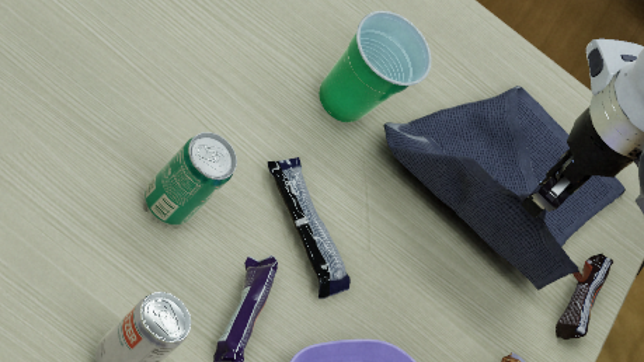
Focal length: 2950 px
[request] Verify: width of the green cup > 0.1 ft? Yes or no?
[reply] yes
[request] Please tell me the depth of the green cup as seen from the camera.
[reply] 10.4 ft
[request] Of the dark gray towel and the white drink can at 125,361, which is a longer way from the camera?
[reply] the dark gray towel
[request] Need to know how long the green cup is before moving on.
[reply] 0.4 ft
